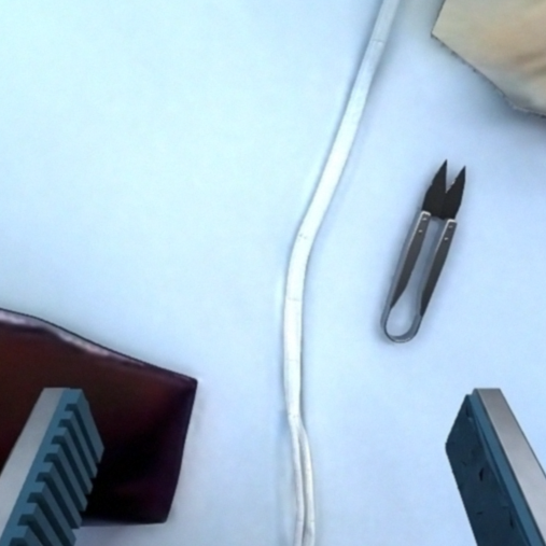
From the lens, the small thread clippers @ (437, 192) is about 0.258 meters away.
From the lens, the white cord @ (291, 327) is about 0.271 meters away.
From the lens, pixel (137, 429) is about 0.278 meters away.
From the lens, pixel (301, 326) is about 0.271 meters away.
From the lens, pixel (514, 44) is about 0.234 meters away.
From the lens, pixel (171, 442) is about 0.283 meters away.
